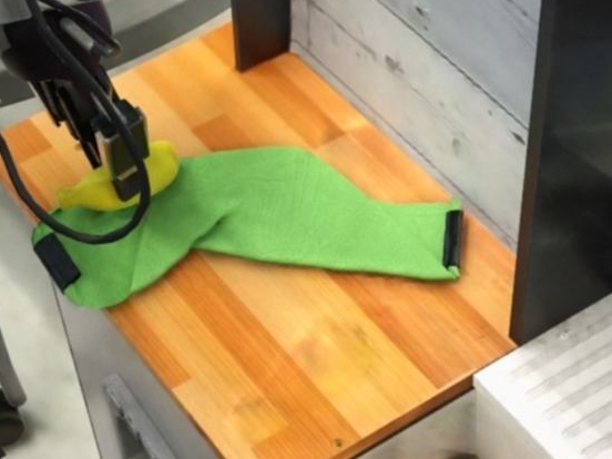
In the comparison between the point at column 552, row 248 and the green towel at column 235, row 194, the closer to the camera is the point at column 552, row 248.
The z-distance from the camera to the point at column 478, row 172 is 111 cm.
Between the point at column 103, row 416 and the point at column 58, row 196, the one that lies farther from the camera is the point at column 103, row 416.
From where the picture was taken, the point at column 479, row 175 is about 111 cm away.
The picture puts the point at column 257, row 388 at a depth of 105 cm.
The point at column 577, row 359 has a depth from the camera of 105 cm.
